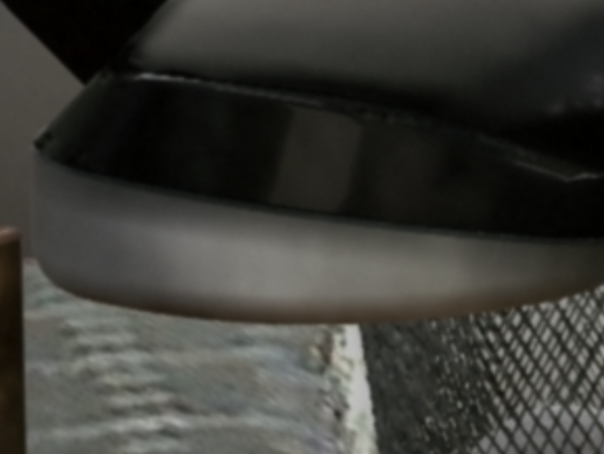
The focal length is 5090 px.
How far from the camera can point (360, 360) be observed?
2.31 metres

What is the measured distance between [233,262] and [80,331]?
5.694ft

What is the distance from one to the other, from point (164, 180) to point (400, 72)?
0.083 ft

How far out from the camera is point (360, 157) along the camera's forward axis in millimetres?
488

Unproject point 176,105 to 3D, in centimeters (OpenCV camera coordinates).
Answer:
(-1.2, -1.2, 49.3)

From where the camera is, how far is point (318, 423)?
2.25 meters

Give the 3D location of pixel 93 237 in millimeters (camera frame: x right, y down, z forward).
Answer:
(-20, 1, 498)

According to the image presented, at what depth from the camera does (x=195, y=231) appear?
0.49 meters

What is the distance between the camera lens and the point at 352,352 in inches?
91.01

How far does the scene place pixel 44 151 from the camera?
50.3 centimetres

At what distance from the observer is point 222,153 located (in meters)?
0.49

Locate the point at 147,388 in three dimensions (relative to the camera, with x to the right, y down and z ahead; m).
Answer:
(-0.067, 0.070, 2.206)

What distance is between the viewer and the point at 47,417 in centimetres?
216.5

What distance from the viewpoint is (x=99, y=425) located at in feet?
7.13

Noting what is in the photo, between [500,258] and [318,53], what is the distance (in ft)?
0.09
